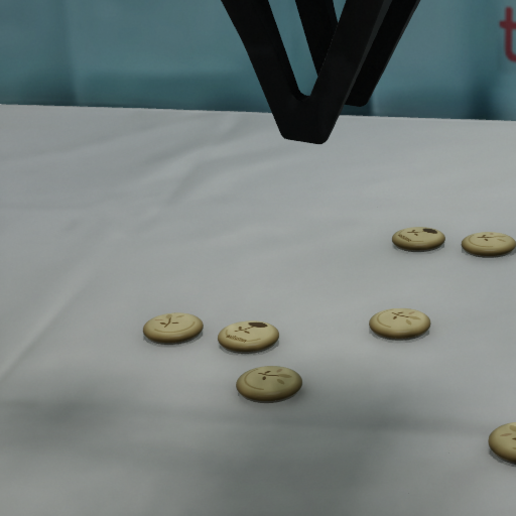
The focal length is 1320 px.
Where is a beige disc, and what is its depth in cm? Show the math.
Location: (155, 332)
Edges: (143, 328), (202, 328)
Size in the image = 202 - 143 = 59 px
Real size ~ 2.5 cm
Depth = focal length * real size / size in the image = 1320 * 2.5 / 59 = 55.9 cm
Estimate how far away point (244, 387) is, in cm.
49.1
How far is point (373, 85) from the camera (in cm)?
44.5
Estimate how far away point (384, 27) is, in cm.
43.6
